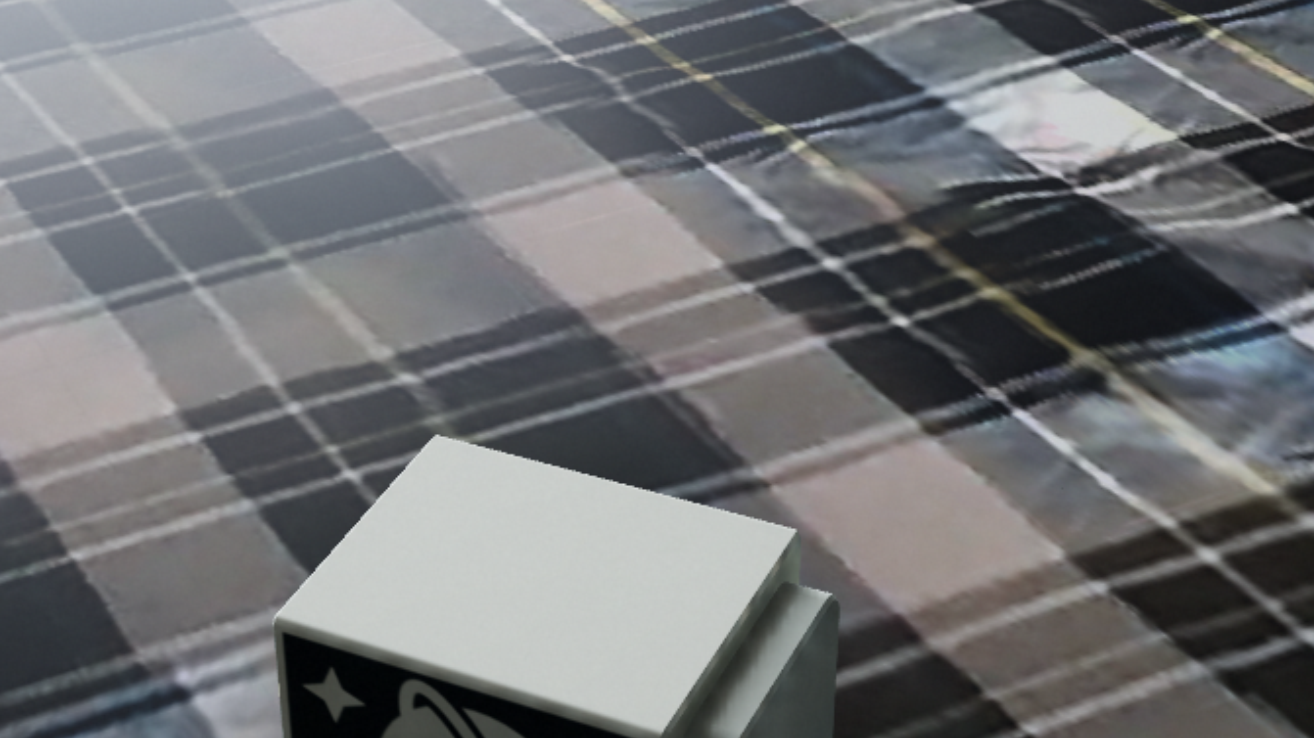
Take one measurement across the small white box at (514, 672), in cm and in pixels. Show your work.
Actual size ~ 4.9 cm
Edges: (276, 672), (836, 672)
Size in the image = 836 - 276 = 560 px
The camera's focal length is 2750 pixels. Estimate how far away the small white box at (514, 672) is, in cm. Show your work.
Depth = focal length * actual size / size in the image = 2750 * 4.9 / 560 = 24.1 cm
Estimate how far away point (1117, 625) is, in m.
0.279
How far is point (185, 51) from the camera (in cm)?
39.7
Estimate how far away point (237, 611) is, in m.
0.287
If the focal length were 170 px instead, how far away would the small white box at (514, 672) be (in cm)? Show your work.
Depth = focal length * actual size / size in the image = 170 * 4.9 / 560 = 1.5 cm
